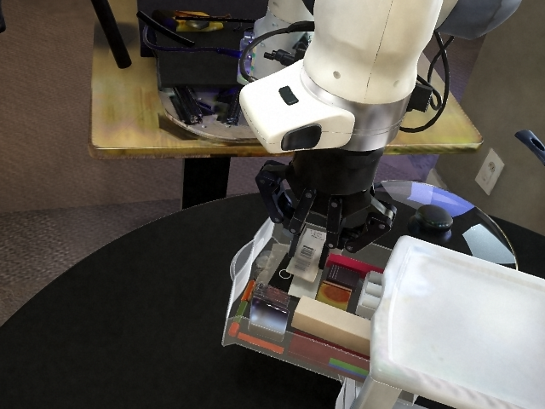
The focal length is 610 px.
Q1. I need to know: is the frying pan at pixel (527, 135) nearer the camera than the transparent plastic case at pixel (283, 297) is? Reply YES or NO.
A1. NO

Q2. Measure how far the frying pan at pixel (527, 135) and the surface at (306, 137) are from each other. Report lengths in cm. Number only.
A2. 62.0

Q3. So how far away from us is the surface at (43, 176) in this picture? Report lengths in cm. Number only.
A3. 194.9

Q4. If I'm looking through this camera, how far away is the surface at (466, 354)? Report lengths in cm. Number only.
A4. 55.4

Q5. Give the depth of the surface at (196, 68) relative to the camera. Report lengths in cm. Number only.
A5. 111.3

